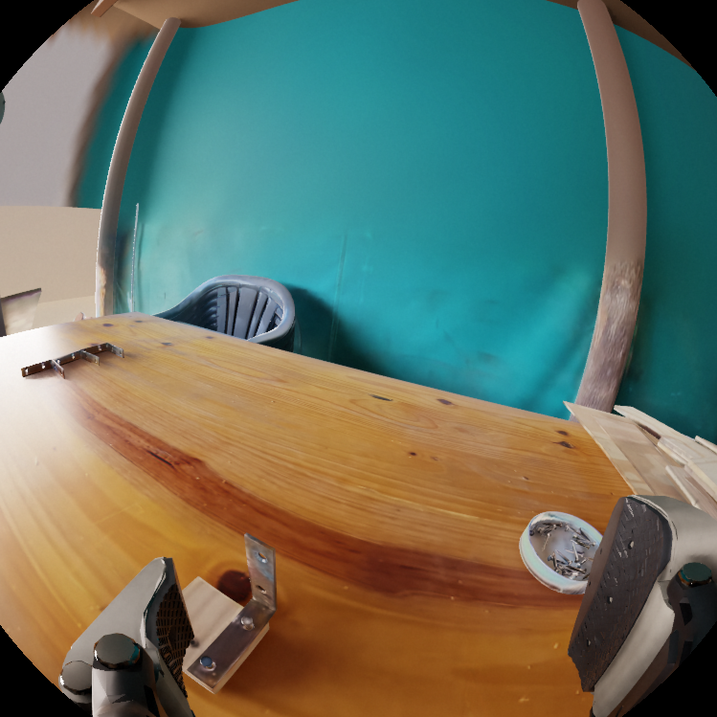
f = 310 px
Query: When you look at this photo, can you tell me which of the two, the pale wooden board at 690,446 or the metal angle bracket at 220,658, is positioned farther away from the camera that took it?
(1) the pale wooden board
(2) the metal angle bracket
Result: 1
Query: When you look at this photo, can you tell me which of the two, the spot at 645,450 or the small square wooden block at 208,624, is positioned farther away from the camera that took it?
(1) the spot at 645,450
(2) the small square wooden block at 208,624
Result: 1
Query: When you look at this photo, can you tell me which of the two, the spot at 221,655 or the spot at 600,589, is positioned farther away from the camera that took it?
(1) the spot at 600,589
(2) the spot at 221,655
Result: 2
Query: When you look at this photo, can you tell me which of the two, the spot at 44,365 or the spot at 644,445, is positioned farther away from the camera that took it?
(1) the spot at 44,365
(2) the spot at 644,445
Result: 2
Query: What's the range from the camera to the spot at 657,453?
(1) 17.0 cm
(2) 35.3 cm
(3) 8.2 cm
Result: 2
